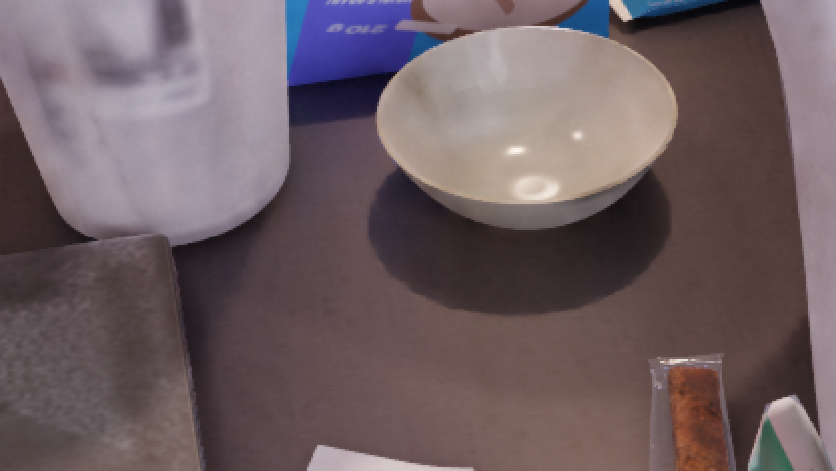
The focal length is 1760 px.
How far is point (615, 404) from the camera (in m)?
0.89
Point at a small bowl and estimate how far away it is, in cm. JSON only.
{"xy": [567, 128], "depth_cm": 103.4}
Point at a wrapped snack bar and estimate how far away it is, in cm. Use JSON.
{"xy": [689, 390], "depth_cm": 86.7}
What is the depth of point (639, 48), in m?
1.12
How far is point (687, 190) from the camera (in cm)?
101.5
